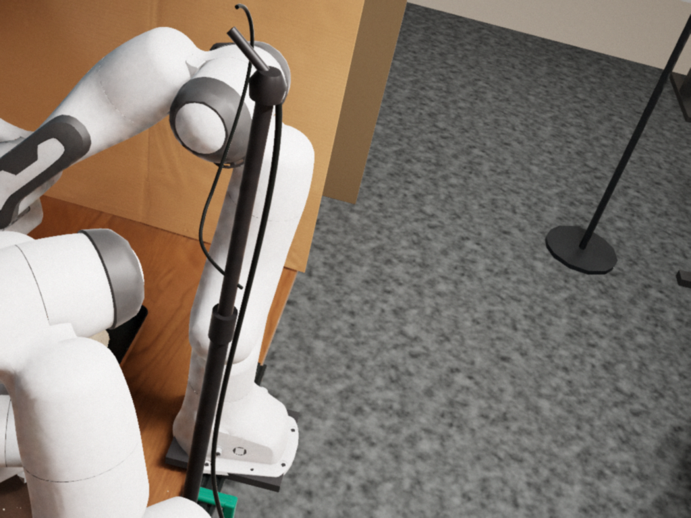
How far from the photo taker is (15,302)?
2.415 feet

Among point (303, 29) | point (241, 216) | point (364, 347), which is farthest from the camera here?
point (364, 347)

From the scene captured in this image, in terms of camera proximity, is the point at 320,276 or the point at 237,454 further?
the point at 320,276

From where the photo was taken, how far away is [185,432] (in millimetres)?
1406

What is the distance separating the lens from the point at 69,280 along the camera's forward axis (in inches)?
30.02

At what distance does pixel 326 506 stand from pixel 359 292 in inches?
37.44

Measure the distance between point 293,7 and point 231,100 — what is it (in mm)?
624

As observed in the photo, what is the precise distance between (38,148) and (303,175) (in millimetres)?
358

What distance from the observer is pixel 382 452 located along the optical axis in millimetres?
2511

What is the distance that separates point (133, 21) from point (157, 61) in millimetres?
664

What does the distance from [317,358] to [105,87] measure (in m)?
1.799

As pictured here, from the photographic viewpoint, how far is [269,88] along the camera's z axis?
74.9 cm

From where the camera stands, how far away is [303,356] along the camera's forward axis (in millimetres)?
2760

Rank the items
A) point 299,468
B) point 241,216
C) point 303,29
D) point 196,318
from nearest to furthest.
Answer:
point 241,216, point 196,318, point 303,29, point 299,468

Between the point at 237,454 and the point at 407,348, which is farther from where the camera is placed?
the point at 407,348

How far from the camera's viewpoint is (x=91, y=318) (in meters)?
0.782

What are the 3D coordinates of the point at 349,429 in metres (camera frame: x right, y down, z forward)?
(0.012, 0.533, 2.554)

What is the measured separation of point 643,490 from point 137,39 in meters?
2.215

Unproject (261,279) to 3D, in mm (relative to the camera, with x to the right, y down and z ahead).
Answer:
(-120, 29, 1167)

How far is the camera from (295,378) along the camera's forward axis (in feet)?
8.775

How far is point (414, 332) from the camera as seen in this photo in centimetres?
296.4

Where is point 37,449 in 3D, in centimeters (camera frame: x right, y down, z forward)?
(-27.4, 16.9, 72.8)

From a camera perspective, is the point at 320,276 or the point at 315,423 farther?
the point at 320,276
